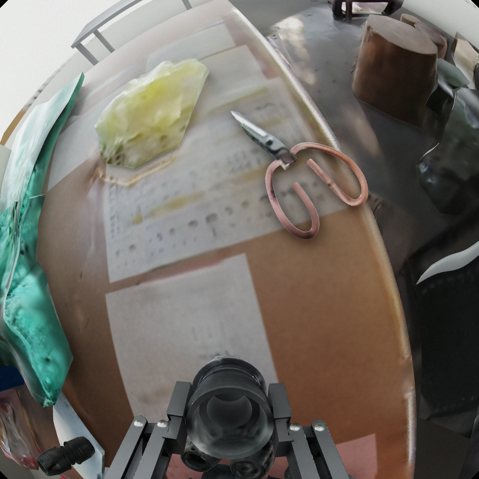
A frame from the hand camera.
Operator: Is the crumpled yellow sheet located at (158, 111) inside 20 cm of the manipulator's finger tips? Reply YES or NO.
Robot: NO
Operator: right shift needed to reach the green plastic bag located at (22, 296)? Reply YES or NO.
Robot: NO
Operator: Forward gap along the approach axis between gripper tips and the green plastic bag located at (22, 296)?
Robot: 12.6 cm
Operator: How far should you strafe to line up with the scissors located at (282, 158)?
Robot: 5.0 cm to the right
Operator: How far ahead of the fingertips, in the direction they point, is the scissors?
Robot: 17.2 cm
Operator: Where does the scissors lie vertically with respect to the gripper's line of approach, according to the wrist camera?
Robot: 12.8 cm up
